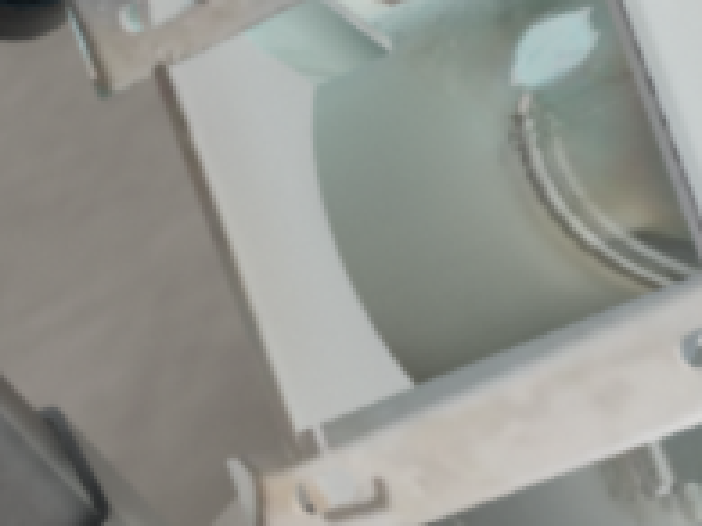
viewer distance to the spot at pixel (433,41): 100.0 cm
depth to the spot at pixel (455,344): 99.6 cm
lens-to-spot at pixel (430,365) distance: 100.4 cm
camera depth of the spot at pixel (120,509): 160.5 cm
